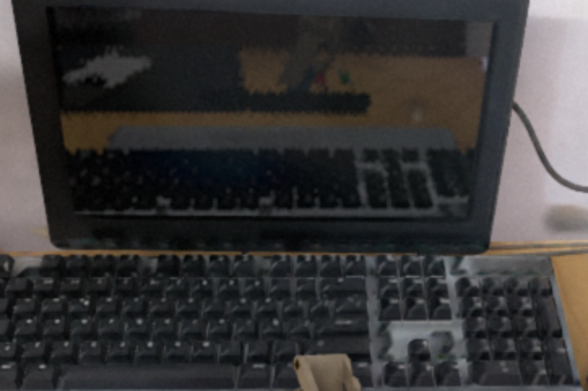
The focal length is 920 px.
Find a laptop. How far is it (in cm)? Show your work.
Location: (211, 78)
Edge pixels: (29, 107), (508, 126)
Apparent span = √((508 − 29)² + (126 − 107)²) = 479 px
Physical span ≈ 36.2 cm
Distance = focal length × physical span ÷ apparent span = 920 × 36.2 ÷ 479 = 69.5 cm
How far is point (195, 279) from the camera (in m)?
0.700
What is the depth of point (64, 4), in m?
0.642
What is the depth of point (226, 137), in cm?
70.6
